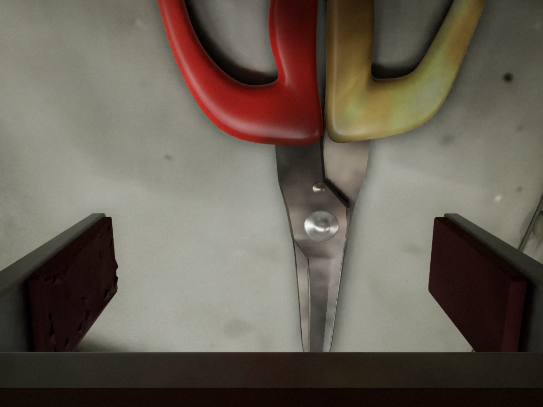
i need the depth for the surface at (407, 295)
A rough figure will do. 18 centimetres
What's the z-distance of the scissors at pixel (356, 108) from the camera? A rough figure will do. 14 centimetres
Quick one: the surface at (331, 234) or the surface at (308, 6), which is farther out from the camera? The surface at (331, 234)
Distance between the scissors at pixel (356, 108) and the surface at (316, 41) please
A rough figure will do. 2 centimetres
